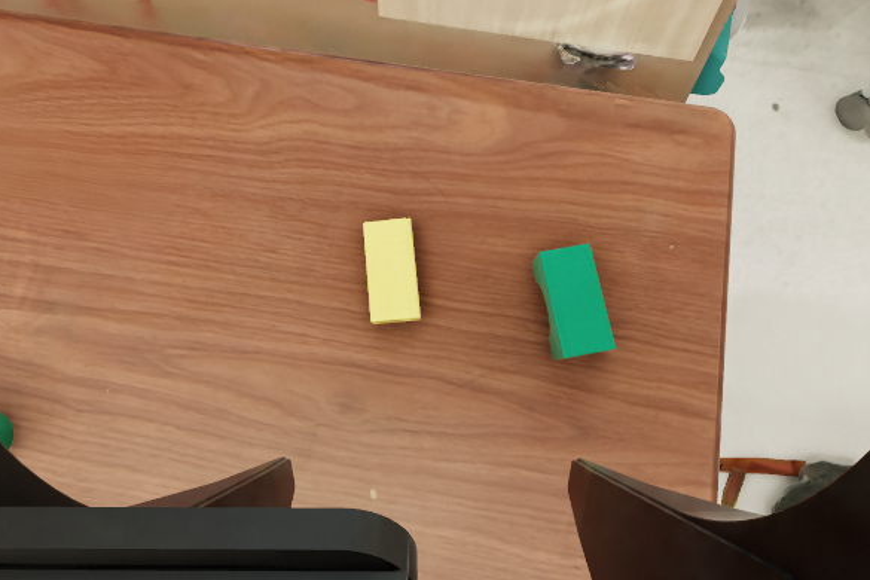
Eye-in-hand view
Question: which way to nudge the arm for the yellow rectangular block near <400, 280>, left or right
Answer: left

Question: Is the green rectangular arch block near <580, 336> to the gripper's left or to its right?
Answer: right

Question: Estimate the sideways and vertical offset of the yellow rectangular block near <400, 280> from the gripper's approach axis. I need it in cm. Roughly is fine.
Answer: left: 2 and down: 6

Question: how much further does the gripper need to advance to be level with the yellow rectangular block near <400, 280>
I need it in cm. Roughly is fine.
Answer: 18

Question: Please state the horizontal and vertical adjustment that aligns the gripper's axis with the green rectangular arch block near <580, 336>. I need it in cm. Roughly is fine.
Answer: right: 8 and down: 7

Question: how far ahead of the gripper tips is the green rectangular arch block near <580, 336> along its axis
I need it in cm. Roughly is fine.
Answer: 15

